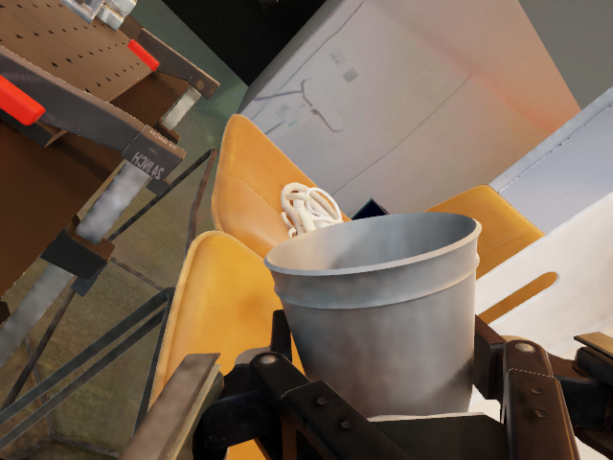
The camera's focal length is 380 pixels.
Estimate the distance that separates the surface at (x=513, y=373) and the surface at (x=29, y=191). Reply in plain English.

The distance of the surface at (x=513, y=373) from the surface at (x=29, y=191) is about 224 mm.

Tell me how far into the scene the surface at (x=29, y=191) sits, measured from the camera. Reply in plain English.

From where the picture was taken, the surface at (x=29, y=191) is about 192 mm away.

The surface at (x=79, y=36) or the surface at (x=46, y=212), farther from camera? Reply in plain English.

From the camera's viewpoint, the farther of the surface at (x=79, y=36) and the surface at (x=46, y=212) is the surface at (x=79, y=36).

